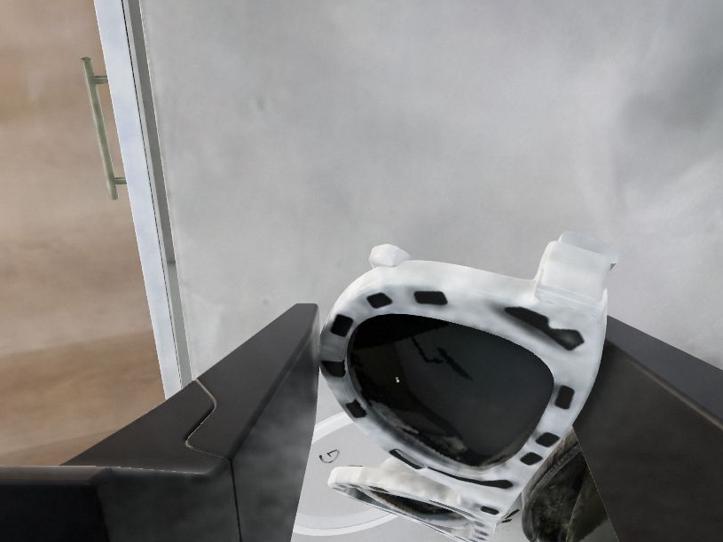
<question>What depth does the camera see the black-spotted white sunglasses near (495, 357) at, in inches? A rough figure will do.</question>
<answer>4 inches</answer>
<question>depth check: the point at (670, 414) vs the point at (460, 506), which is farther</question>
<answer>the point at (460, 506)</answer>
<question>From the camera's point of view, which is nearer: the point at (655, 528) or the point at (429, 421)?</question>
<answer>the point at (655, 528)</answer>
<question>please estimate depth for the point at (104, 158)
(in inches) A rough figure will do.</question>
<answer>22 inches</answer>
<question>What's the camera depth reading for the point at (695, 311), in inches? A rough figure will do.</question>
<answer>14 inches</answer>
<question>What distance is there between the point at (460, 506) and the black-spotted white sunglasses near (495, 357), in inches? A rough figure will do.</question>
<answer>2 inches</answer>
